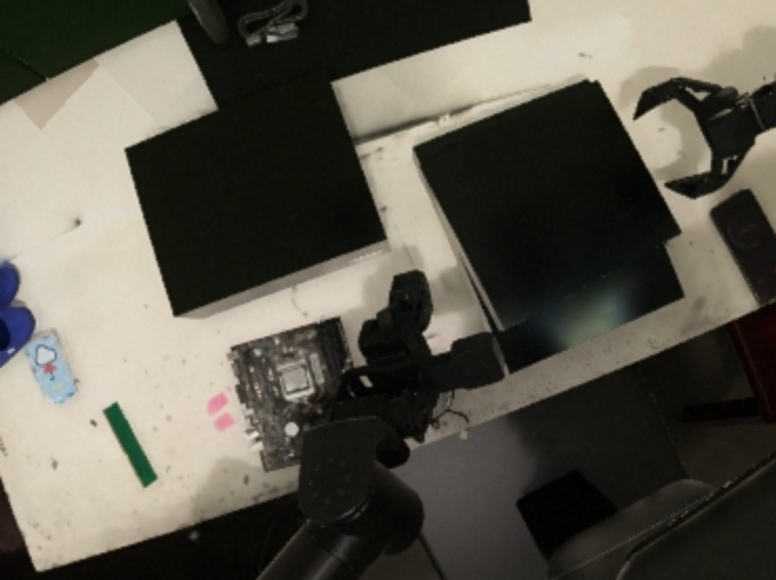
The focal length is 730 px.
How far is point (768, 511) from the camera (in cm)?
24.6
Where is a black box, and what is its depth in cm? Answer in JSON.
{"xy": [272, 185], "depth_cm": 90.4}
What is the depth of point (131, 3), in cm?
94.8
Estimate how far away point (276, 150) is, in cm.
90.5
